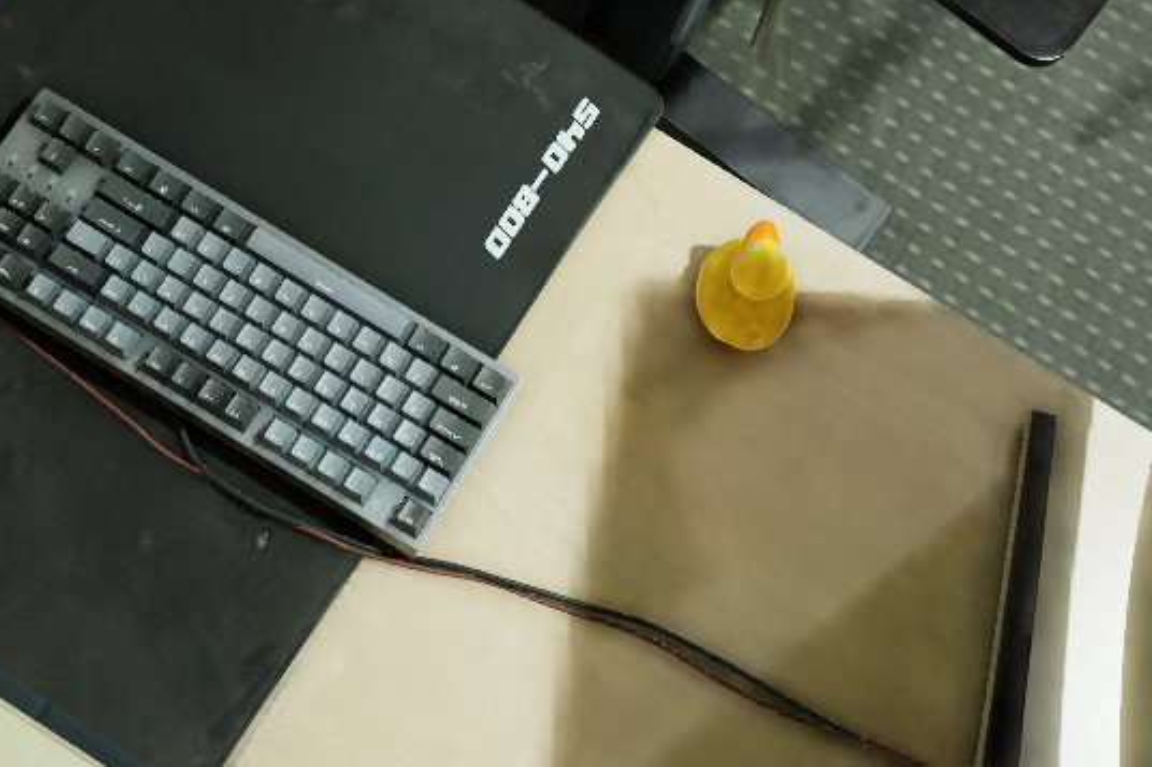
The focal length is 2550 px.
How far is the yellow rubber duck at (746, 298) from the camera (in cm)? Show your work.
True size: about 7.4 cm
Endpoints: (726, 240), (763, 345)
Size in the image = sqrt((763 - 726)^2 + (345 - 240)^2) = 111 px
Distance = focal length * true size / size in the image = 2550 * 7.4 / 111 = 170.0 cm
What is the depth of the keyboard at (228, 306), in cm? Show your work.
True size: about 13.5 cm
Endpoints: (167, 406), (277, 228)
Size in the image = sqrt((277 - 167)^2 + (406 - 228)^2) = 209 px
Distance = focal length * true size / size in the image = 2550 * 13.5 / 209 = 164.7 cm
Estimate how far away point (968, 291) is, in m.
2.474
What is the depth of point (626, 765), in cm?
156.0
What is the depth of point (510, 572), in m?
1.583
